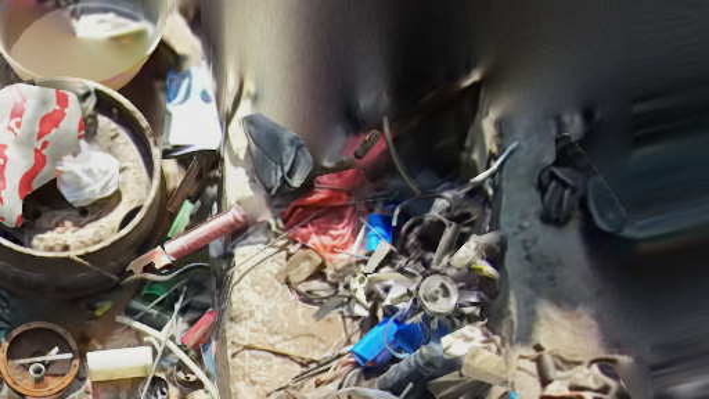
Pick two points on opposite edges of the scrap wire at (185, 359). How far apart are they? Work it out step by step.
Real size: about 14.7 cm
Opposite edges: (167, 339), (217, 395)
Apparent size = sqrt((217 - 167)^2 + (395 - 339)^2) = 75 px
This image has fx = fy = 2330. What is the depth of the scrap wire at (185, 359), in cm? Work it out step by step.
Depth = focal length * real size / apparent size = 2330 * 14.7 / 75 = 456.7 cm
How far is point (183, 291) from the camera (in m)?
4.50
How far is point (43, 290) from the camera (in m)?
4.52
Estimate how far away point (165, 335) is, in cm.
447.2
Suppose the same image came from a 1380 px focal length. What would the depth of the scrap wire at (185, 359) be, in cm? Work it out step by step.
Depth = focal length * real size / apparent size = 1380 * 14.7 / 75 = 270.5 cm
